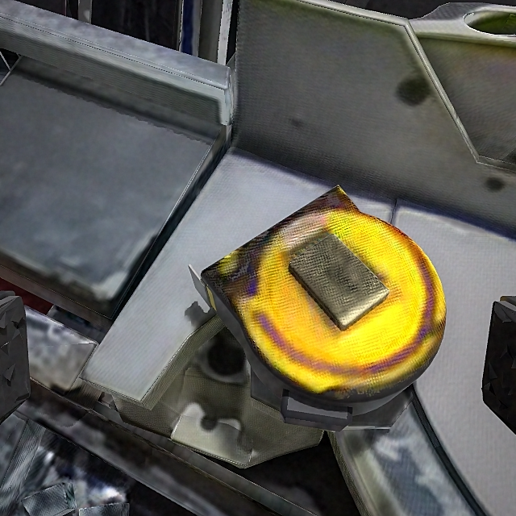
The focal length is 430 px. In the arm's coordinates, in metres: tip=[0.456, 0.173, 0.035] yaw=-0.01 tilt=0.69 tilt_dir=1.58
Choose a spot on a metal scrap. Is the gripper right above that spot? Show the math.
Metal scrap: at (47, 499)
Going straight down, the gripper lands at: (260, 431)
Gap right in the picture ~ -0.109 m
Gap up in the picture ~ -0.029 m
Picture right, in the arm's axes = (cos(yaw), sin(yaw)) = (cos(-0.01), sin(-0.01)) = (1.000, -0.010)
Picture up, in the arm's axes = (-sin(yaw), cos(yaw)) = (0.010, 1.000)
Move = gap right * picture right + gap up * picture up = -0.109 * (1.000, -0.010) + (-0.029) * (0.010, 1.000) = (-0.109, -0.028) m
Goal = tip + move = (0.456, 0.173) + (-0.109, -0.028) = (0.347, 0.145) m
Distance to move = sqrt((-0.109)**2 + (-0.028)**2) = 0.113 m
Lined up (within 0.02 m)? 0.113 >= 0.02, so no
